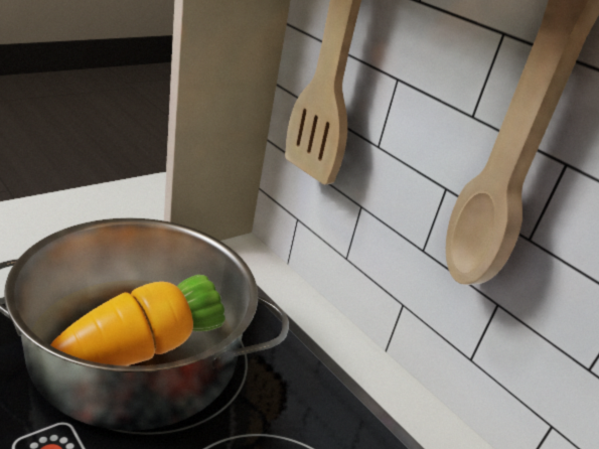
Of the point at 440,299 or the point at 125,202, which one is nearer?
the point at 440,299

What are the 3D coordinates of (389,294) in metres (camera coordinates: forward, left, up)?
(0.357, -0.051, -0.041)

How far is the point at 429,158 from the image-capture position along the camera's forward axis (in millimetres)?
318

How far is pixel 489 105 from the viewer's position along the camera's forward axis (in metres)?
0.286

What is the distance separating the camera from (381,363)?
35.8 cm

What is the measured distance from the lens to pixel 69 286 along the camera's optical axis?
335mm

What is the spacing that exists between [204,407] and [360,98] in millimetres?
184

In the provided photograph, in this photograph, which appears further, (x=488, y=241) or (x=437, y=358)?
(x=437, y=358)

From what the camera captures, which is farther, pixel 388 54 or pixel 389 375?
pixel 389 375

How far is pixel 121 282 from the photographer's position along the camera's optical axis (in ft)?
1.169

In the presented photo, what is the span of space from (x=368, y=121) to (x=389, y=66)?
3.1 cm

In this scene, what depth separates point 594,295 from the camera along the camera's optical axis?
0.263 metres

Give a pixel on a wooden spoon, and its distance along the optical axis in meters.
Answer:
[478, 213], 0.277 meters

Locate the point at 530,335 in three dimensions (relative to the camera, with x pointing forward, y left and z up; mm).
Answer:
(290, -106, -52)

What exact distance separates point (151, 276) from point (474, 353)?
186 millimetres

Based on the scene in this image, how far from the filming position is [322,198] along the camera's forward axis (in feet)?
1.269

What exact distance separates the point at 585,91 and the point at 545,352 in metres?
0.114

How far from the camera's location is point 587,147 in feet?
0.840

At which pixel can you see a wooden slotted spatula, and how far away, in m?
(320,118), 0.340 m
